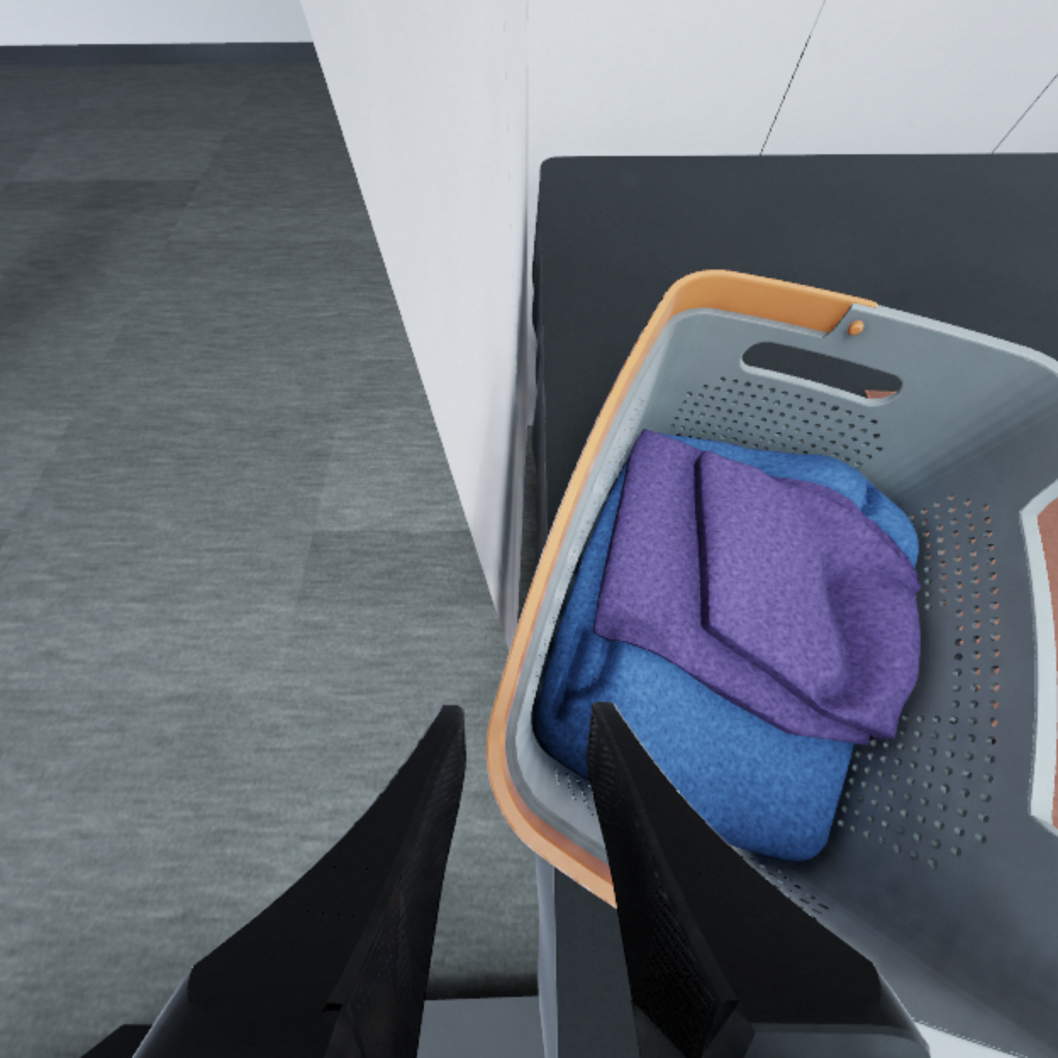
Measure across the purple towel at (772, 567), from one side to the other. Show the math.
True span ≈ 18.8 cm
Opposite edges: (730, 701), (801, 480)
Apparent span = √((801 - 730)² + (701 - 480)²) = 232 px
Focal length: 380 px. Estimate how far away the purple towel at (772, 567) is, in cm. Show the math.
Distance = focal length · true span / apparent span = 380 · 18.8 / 232 = 30.8 cm
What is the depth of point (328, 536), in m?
1.237
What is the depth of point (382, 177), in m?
0.090
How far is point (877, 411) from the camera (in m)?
0.303
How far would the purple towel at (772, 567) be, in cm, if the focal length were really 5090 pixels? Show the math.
Distance = focal length · true span / apparent span = 5090 · 18.8 / 232 = 412.5 cm
